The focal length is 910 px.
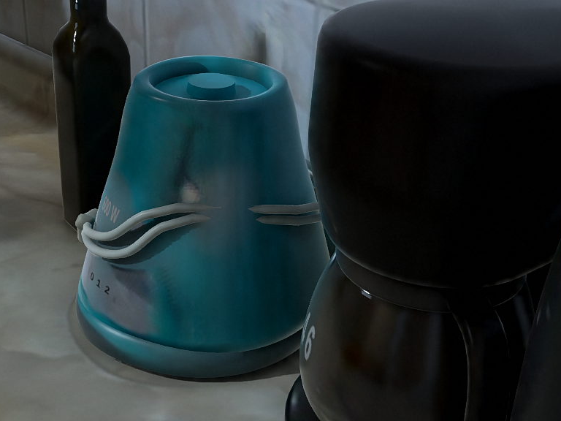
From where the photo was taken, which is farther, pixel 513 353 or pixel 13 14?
pixel 13 14

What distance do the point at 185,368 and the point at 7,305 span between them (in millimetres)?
152

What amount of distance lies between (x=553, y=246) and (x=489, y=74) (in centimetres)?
10.2

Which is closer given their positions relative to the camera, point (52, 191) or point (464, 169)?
point (464, 169)

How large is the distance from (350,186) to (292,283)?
0.651 feet

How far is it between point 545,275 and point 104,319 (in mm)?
275

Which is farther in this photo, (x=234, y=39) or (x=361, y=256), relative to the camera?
(x=234, y=39)

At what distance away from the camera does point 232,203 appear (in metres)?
0.55

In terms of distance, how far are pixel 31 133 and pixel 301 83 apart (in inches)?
13.46

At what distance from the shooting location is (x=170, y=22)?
78.0 centimetres

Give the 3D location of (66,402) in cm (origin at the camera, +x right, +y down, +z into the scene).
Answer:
(-12.8, 11.4, 54.5)

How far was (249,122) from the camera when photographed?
54.0cm

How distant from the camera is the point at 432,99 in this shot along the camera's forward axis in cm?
35.5

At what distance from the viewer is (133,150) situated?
558 millimetres

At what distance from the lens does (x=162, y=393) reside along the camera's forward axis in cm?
55.6

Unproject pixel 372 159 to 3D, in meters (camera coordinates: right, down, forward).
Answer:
(0.038, -0.021, 0.378)

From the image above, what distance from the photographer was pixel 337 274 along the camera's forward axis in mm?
449

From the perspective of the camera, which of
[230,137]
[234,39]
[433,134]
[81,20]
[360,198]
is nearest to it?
[433,134]

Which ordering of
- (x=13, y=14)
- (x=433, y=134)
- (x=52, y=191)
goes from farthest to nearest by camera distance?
(x=13, y=14)
(x=52, y=191)
(x=433, y=134)

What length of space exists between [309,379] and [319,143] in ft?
0.43

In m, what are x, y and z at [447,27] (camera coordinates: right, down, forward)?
(0.071, -0.078, 0.385)

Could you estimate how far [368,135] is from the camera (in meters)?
0.38

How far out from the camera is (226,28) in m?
0.73
